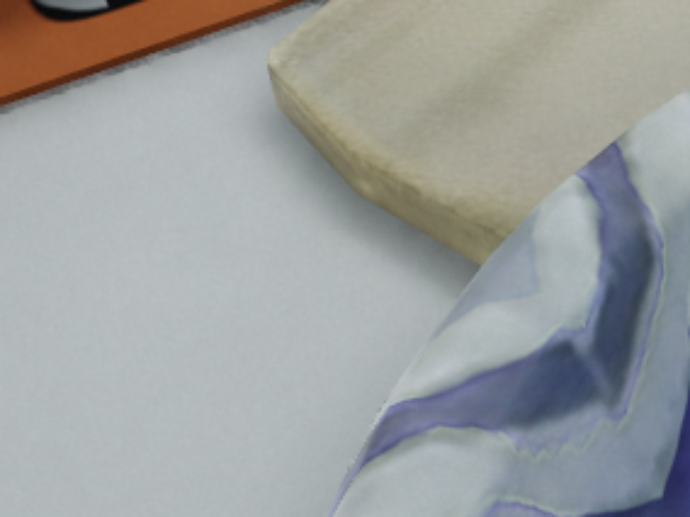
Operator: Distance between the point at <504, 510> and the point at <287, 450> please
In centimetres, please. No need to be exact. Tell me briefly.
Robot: Roughly 5 centimetres.
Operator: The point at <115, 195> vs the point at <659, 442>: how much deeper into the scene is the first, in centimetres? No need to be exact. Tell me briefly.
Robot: by 7 centimetres
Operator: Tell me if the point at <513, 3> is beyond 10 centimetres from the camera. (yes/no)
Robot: Yes.
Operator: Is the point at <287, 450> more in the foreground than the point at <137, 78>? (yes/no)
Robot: Yes.
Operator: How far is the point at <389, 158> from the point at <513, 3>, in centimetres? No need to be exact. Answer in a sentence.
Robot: I'd say 3 centimetres.
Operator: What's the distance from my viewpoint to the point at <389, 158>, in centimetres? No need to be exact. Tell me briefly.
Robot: Estimated at 18 centimetres.
